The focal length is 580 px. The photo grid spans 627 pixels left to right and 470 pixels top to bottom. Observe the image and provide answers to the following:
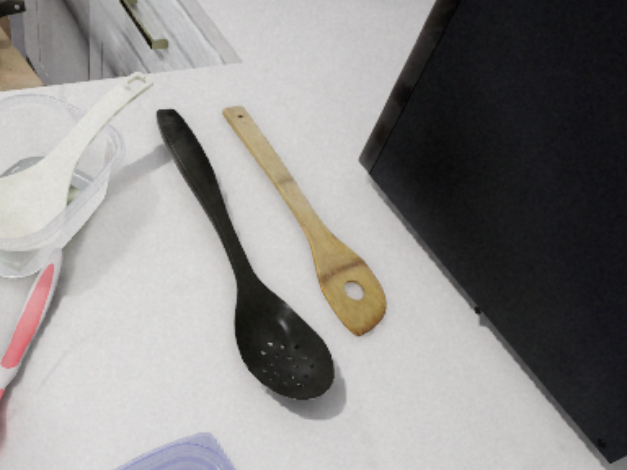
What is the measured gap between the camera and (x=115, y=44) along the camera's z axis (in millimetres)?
1121

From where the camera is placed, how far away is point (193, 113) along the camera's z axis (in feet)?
2.083

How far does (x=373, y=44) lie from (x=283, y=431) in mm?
591

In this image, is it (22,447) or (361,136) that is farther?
(361,136)

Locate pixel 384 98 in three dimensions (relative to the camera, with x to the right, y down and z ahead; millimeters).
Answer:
(94, -181, 761)

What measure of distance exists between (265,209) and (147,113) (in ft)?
0.552

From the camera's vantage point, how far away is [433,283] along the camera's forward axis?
584 millimetres

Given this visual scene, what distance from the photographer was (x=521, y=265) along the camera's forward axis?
0.490m

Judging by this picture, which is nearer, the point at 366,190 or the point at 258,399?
the point at 258,399

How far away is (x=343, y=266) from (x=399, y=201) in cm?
9.5

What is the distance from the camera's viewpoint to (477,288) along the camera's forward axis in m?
0.539

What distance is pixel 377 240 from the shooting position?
1.961 ft

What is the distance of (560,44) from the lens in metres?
0.406

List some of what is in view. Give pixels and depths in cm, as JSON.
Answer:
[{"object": "black slotted spoon", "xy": [262, 323], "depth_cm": 49.3}, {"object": "white utensil", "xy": [51, 180], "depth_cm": 47.6}, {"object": "light wooden utensil", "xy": [327, 261], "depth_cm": 54.9}]

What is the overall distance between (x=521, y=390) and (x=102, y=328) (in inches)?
14.72

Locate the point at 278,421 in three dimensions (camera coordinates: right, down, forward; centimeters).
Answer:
(-2.7, 14.5, 44.8)

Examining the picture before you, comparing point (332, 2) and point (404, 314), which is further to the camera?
point (332, 2)

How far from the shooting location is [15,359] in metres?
0.410
